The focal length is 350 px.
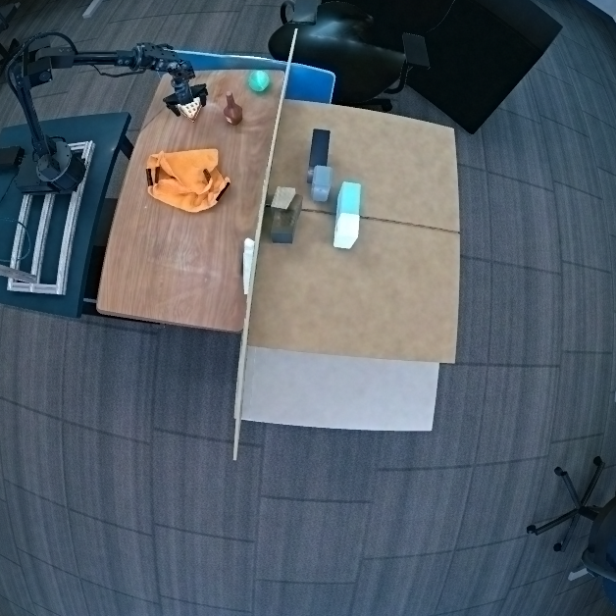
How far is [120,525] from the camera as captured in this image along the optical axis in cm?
130.2

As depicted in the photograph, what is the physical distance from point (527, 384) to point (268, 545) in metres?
1.472

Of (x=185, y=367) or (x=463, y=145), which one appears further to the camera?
(x=463, y=145)

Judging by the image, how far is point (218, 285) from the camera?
678 mm

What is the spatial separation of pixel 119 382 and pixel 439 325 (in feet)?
4.485

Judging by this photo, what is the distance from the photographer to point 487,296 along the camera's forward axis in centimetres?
149.7

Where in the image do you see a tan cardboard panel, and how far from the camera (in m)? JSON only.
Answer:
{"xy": [266, 180], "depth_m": 0.533}

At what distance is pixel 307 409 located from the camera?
2.542 feet

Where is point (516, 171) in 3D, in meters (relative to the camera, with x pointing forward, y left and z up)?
(1.576, -1.161, 0.751)

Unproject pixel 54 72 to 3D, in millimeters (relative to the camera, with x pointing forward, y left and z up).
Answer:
(1494, 1731, 1553)

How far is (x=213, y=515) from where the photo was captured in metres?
1.340

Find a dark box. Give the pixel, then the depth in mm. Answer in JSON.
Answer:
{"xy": [317, 142], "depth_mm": 543}

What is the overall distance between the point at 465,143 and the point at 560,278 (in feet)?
2.957

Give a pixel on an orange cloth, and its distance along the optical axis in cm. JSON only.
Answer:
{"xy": [198, 179], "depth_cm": 68.4}

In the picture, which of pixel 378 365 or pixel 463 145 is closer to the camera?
pixel 378 365

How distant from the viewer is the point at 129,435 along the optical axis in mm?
1353

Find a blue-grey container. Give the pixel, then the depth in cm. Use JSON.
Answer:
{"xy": [320, 175], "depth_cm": 53.2}

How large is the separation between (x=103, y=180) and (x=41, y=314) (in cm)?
113.9

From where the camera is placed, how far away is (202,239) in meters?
0.684

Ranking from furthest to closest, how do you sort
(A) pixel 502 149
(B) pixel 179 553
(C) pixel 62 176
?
(A) pixel 502 149
(B) pixel 179 553
(C) pixel 62 176

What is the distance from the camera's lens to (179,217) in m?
0.686

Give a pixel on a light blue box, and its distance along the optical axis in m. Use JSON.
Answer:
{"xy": [347, 206], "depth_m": 0.540}
